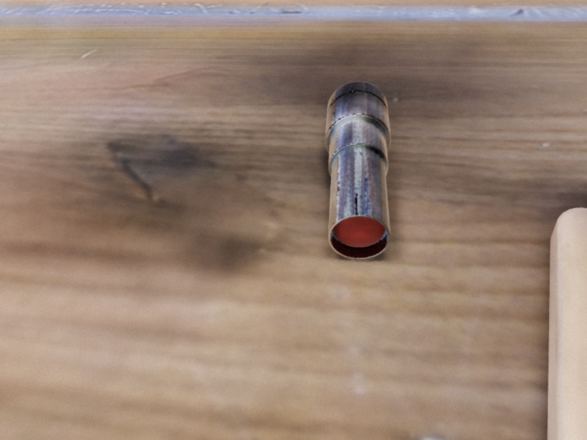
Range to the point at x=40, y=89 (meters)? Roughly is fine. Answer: ~0.21 m.
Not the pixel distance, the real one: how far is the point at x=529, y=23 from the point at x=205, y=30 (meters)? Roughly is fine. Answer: ~0.15 m.
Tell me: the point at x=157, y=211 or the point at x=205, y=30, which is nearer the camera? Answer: The point at x=157, y=211.
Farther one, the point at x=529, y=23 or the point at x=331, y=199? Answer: The point at x=529, y=23.
